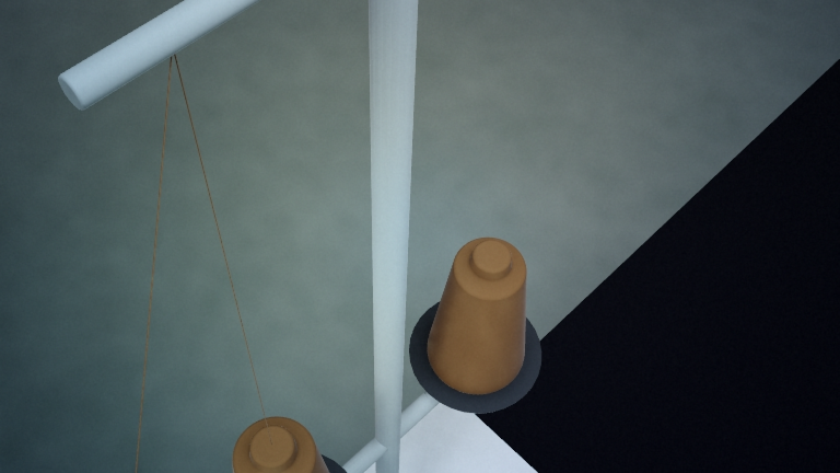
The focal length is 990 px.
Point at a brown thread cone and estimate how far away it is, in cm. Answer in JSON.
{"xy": [475, 296], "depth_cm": 55.3}
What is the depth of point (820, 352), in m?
1.741
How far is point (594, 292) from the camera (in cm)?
179.3
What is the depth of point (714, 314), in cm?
177.6
